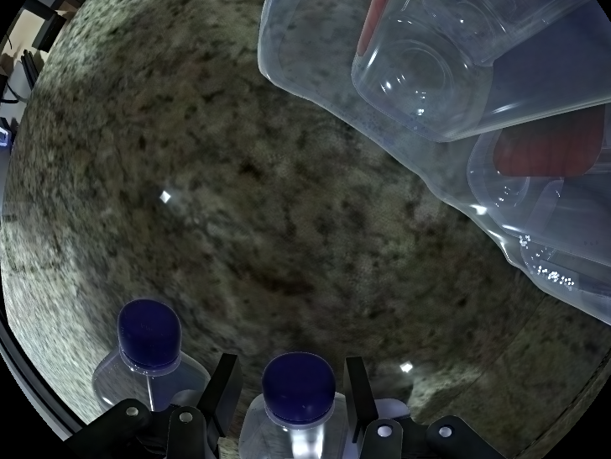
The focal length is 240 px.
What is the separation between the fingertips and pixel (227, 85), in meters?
0.136
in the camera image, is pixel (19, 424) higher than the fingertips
no
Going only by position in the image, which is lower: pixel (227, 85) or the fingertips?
the fingertips
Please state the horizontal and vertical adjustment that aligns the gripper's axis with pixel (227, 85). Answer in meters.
0.031 left and 0.131 up
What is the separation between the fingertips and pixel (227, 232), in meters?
0.071
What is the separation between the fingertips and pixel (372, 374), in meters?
0.055
